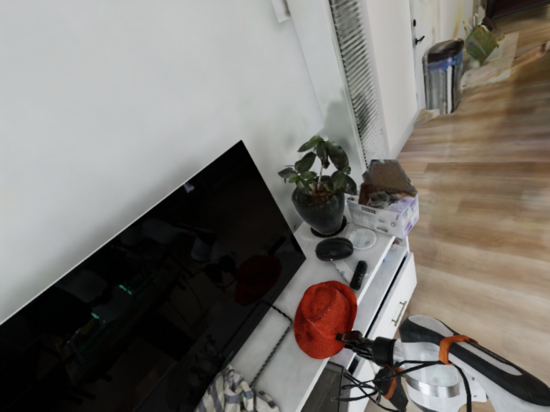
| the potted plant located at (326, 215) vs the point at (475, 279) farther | The point at (475, 279) |
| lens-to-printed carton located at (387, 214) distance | 929 millimetres |
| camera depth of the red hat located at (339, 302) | 779 millimetres |
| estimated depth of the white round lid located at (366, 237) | 1026 millimetres |
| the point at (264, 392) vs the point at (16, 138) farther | The point at (264, 392) |
